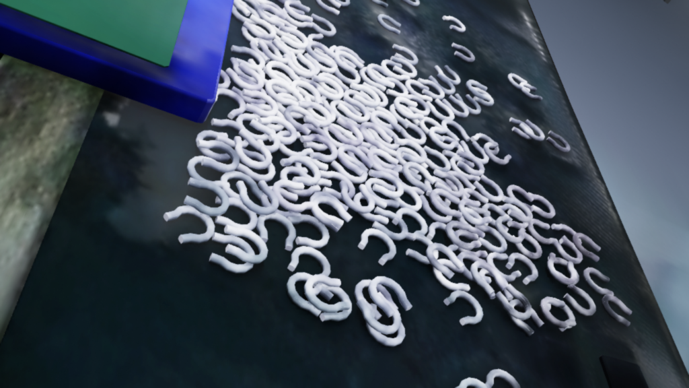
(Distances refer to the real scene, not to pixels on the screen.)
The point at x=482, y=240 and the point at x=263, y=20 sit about 185mm from each other.
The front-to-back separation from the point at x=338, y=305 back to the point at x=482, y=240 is 99mm.
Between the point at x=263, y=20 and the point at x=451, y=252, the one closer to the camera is the point at x=451, y=252.
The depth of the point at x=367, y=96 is 469mm.
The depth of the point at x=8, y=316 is 246mm.
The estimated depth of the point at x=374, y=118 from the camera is 448mm.
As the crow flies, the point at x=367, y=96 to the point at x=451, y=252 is 126mm.
